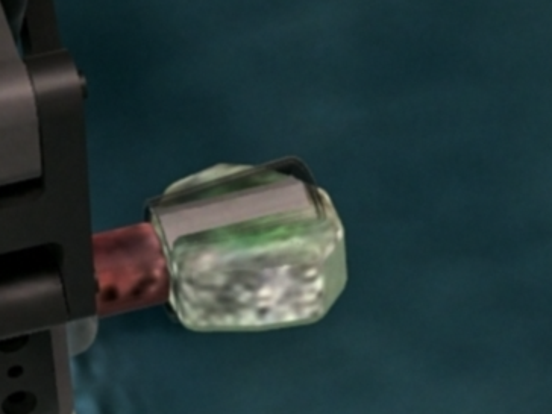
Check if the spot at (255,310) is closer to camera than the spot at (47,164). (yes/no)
no
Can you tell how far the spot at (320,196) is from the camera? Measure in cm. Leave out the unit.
66.7
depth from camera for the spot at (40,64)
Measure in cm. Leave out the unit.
55.0
